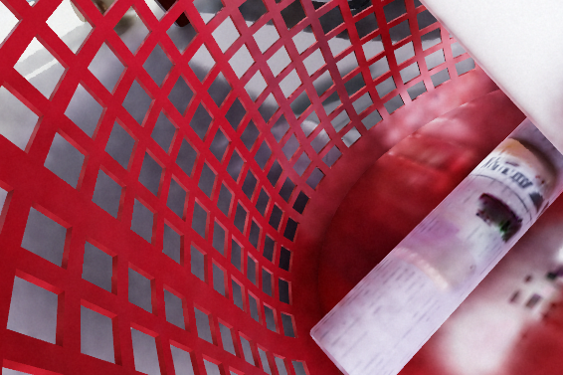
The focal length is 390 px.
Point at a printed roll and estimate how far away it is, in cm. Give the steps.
Location: (424, 294)
Opposite edges: (416, 226), (475, 286)
Span in the image = √((475 − 416)² + (286 − 226)²) = 84 px
Physical span ≈ 4.8 cm
Distance = focal length × physical span ÷ span in the image = 390 × 4.8 ÷ 84 = 22.3 cm
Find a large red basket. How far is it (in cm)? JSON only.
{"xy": [548, 338], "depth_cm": 22.6}
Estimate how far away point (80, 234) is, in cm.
12.4
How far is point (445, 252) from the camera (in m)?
0.220
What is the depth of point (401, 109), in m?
0.359
